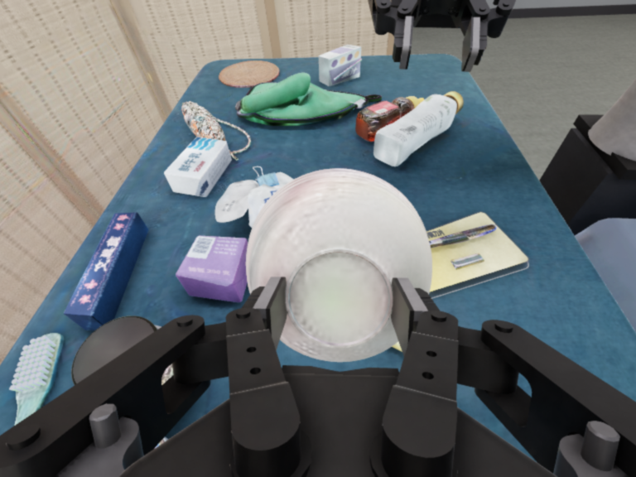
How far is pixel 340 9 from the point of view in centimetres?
118.3

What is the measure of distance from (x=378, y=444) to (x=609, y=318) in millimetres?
443

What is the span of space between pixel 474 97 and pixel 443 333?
2.515 feet

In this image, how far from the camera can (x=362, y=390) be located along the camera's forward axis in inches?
3.00

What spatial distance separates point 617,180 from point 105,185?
134.8 centimetres

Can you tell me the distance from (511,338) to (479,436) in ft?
0.14

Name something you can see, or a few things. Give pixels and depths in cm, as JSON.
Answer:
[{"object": "purple box", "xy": [226, 277], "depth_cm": 36.2}, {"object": "dark blue box", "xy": [91, 307], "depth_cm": 35.5}]

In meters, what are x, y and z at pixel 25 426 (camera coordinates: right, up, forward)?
(-0.058, -0.037, 0.063)

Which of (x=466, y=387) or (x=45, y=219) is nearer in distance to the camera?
(x=466, y=387)

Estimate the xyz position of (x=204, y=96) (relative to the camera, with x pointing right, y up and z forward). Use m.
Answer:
(-0.272, 0.341, 0.766)

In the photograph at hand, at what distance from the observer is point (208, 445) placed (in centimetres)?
6.2

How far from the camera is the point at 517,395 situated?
0.327 feet

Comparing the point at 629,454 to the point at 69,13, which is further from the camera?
the point at 69,13

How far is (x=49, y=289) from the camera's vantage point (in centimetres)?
94.9

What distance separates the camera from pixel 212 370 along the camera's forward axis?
0.351 ft

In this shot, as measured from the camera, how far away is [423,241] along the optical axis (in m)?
0.17

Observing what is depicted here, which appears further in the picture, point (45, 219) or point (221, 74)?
point (45, 219)

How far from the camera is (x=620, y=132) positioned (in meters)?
0.52
